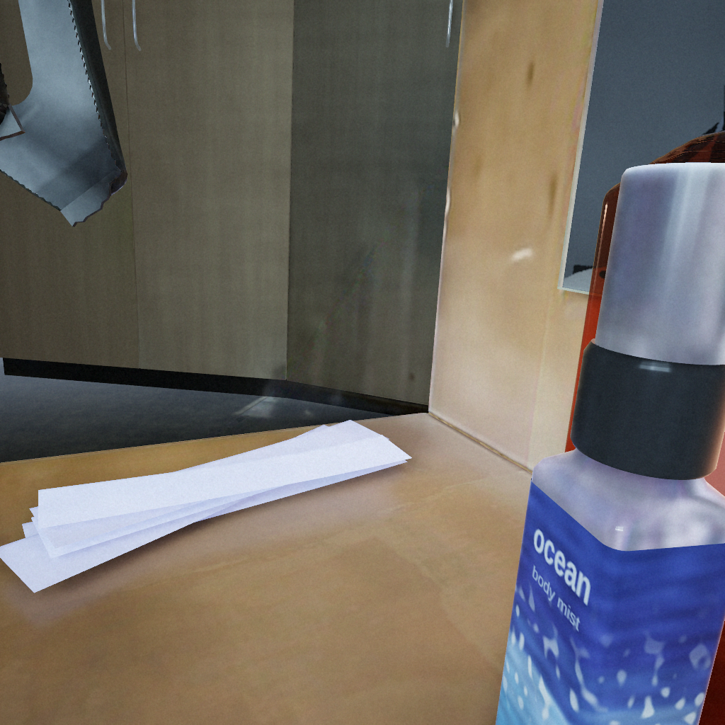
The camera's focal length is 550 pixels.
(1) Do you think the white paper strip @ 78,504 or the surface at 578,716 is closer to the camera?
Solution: The surface at 578,716
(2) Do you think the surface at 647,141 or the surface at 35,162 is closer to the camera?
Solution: The surface at 35,162
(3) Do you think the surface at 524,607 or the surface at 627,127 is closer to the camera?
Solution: The surface at 524,607
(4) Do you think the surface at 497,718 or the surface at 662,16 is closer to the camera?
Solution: The surface at 497,718
